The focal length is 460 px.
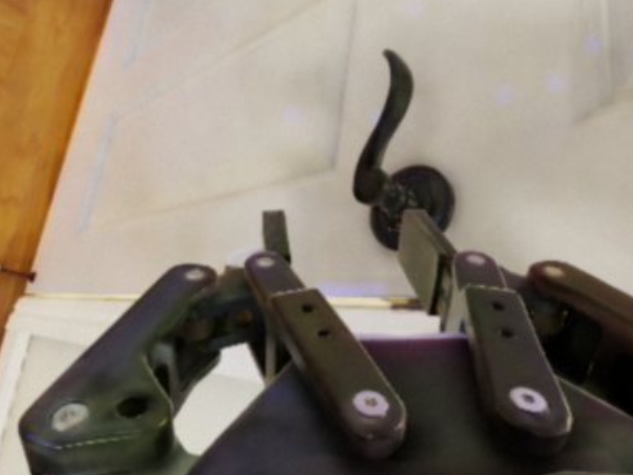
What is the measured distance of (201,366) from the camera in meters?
0.118

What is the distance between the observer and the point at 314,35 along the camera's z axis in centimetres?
47.9

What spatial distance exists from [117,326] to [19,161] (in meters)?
1.048

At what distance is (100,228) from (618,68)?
71.7cm

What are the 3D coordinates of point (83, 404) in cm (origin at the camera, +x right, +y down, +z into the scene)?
(-3.9, 2.8, 7.5)

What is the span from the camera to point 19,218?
3.050ft

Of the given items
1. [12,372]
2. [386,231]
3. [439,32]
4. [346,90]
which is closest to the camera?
[386,231]

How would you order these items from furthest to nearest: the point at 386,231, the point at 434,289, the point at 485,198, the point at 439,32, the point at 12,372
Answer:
the point at 12,372
the point at 439,32
the point at 386,231
the point at 485,198
the point at 434,289

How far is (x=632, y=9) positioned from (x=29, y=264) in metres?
1.048

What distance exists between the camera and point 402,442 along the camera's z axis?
76 mm

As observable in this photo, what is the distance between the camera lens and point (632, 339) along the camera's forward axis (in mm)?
106

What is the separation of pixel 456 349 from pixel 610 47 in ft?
0.909

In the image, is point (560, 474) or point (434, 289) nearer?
point (560, 474)

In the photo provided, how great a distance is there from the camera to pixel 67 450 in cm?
6.8

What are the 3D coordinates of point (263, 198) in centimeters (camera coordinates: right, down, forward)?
(-5.5, -3.9, 45.7)

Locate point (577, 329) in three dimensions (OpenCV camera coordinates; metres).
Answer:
(0.067, 0.024, 0.126)

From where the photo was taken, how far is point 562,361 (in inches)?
5.06

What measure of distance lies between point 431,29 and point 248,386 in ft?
1.097

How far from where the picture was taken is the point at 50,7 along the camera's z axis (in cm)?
101.1

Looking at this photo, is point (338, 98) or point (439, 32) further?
point (338, 98)

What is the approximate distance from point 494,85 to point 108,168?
673 millimetres

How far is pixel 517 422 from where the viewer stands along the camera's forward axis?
2.90 inches

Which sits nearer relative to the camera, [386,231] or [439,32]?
[386,231]
